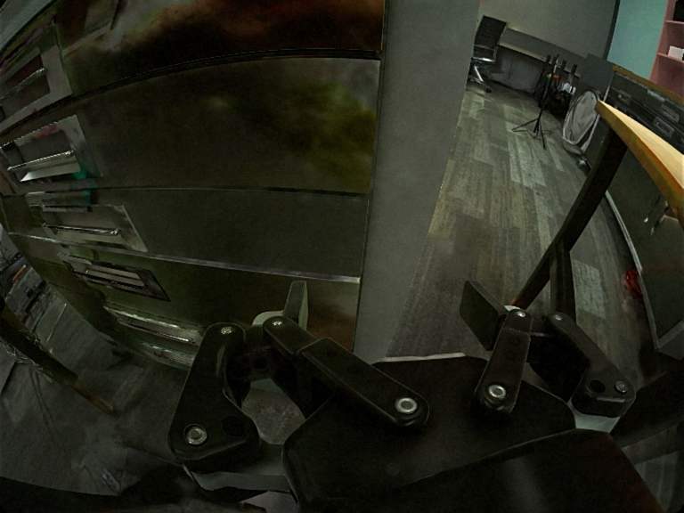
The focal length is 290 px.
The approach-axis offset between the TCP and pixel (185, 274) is 9 cm.
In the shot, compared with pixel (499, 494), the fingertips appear higher.
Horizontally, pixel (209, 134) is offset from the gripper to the left.
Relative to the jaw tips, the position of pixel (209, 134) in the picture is higher.
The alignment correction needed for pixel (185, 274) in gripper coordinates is 17 cm left and 3 cm down.
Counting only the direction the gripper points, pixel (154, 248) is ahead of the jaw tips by 8 cm.
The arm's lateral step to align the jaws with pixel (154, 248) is 20 cm left.
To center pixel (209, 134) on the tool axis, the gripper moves 10 cm left and 9 cm up.
